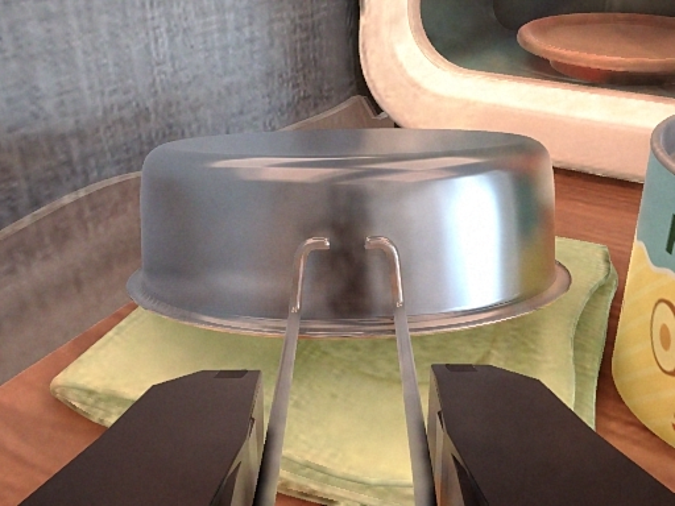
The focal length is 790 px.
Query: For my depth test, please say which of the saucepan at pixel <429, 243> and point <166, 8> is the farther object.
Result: point <166, 8>
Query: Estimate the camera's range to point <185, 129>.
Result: ~0.239 metres
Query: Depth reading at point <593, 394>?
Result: ~0.165 metres
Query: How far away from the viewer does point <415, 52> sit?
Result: ~0.297 metres
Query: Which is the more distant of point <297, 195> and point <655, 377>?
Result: point <655, 377>
